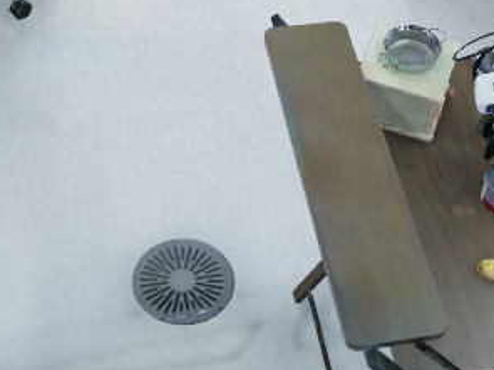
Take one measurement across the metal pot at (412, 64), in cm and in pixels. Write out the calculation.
Actual span ≈ 10.0 cm
Edge pixels: (383, 38), (438, 57)
Span in pixels = √((438 − 383)² + (57 − 38)²) = 58 px
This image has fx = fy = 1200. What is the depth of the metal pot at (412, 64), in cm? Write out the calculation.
Depth = focal length × actual span ÷ span in pixels = 1200 × 10.0 ÷ 58 = 206.9 cm
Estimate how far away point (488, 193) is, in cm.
196.2
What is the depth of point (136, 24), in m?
3.266
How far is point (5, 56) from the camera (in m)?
3.142
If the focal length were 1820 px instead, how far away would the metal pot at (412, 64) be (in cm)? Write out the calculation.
Depth = focal length × actual span ÷ span in pixels = 1820 × 10.0 ÷ 58 = 313.8 cm
